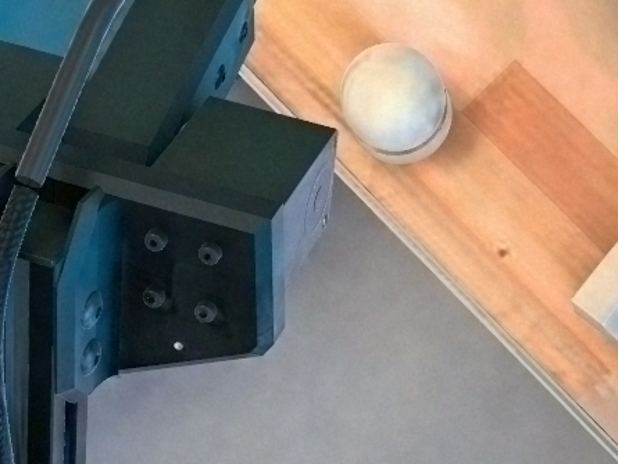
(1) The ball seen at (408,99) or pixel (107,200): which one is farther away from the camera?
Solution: the ball seen at (408,99)
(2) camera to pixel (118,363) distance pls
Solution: approx. 47.5 centimeters
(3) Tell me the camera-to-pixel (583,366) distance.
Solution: approx. 79.9 centimeters
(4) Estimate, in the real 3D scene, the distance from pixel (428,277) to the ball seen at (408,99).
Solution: approx. 58.9 centimeters
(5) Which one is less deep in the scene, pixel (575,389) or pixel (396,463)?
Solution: pixel (575,389)
